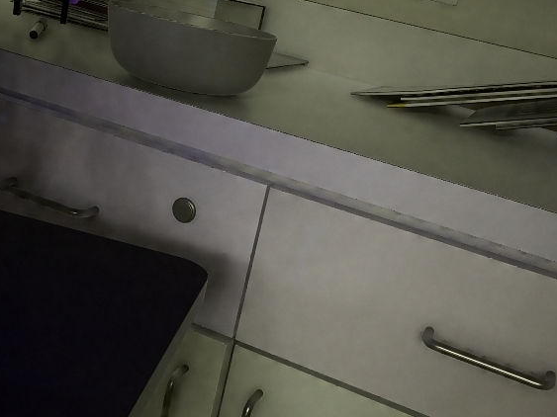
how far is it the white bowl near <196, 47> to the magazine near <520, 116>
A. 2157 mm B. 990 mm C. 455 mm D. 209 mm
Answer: C. 455 mm
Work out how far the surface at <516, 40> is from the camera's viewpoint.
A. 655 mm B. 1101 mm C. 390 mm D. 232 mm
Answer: B. 1101 mm
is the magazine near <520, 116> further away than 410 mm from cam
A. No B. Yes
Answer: B. Yes
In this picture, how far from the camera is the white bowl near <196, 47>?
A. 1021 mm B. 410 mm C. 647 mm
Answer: C. 647 mm
